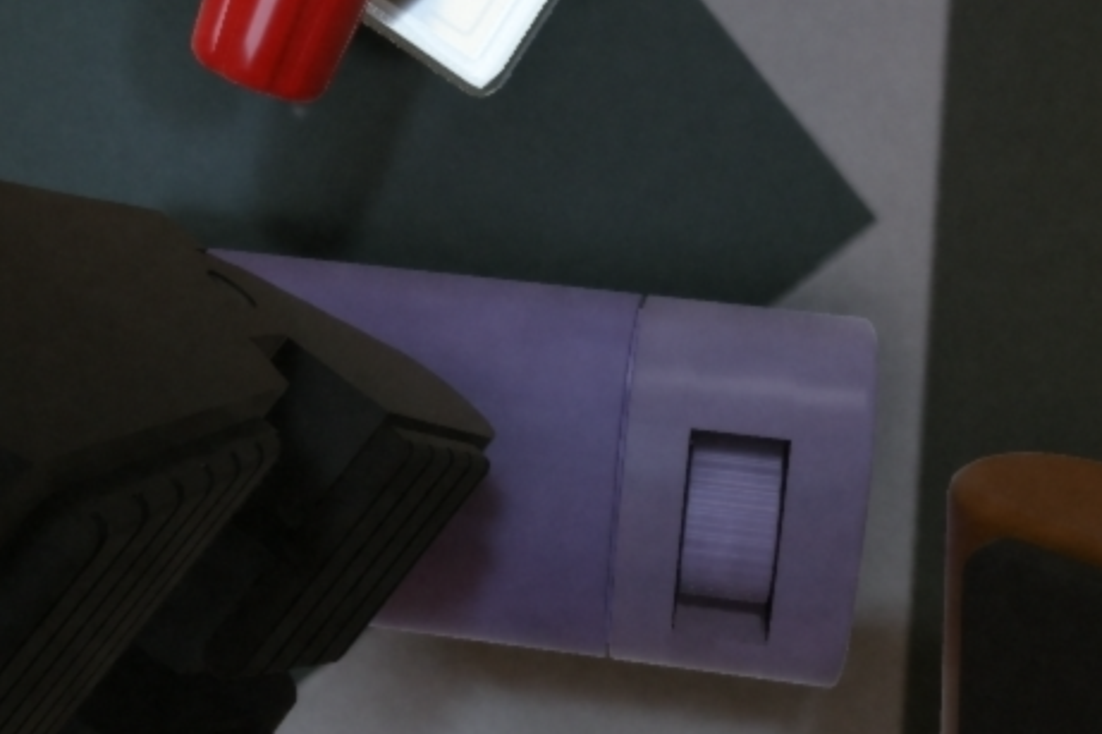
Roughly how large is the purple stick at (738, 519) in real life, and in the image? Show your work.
Actual size ≈ 3.8 cm
Opposite edges: (722, 673), (762, 306)
Size in the image = sqrt((762 - 722)^2 + (673 - 306)^2) = 369 px
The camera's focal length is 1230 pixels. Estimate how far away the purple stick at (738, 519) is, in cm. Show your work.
Depth = focal length * actual size / size in the image = 1230 * 3.8 / 369 = 12.7 cm
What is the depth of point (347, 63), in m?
0.14
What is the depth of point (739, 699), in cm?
15.3
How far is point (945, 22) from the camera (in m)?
0.13
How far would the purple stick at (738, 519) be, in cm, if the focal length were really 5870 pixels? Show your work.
Depth = focal length * actual size / size in the image = 5870 * 3.8 / 369 = 60.4 cm
